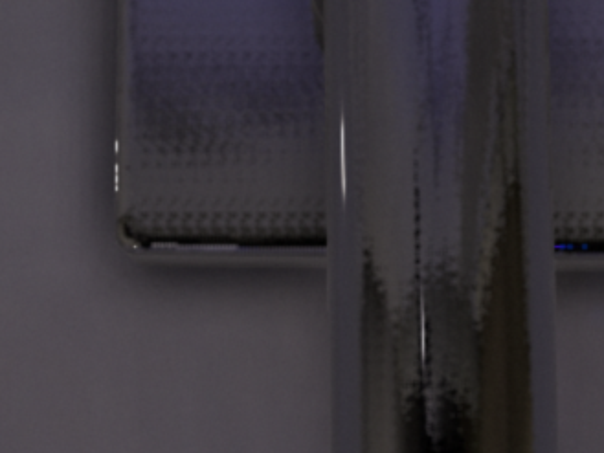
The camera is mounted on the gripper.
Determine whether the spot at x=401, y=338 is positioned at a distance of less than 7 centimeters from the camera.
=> no
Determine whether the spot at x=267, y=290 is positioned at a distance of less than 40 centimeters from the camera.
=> yes
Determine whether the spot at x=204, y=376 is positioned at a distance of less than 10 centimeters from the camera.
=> no
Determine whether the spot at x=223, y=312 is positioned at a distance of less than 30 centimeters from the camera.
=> yes
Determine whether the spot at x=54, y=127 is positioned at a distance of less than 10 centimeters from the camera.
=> no
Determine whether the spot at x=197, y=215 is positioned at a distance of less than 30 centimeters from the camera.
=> yes
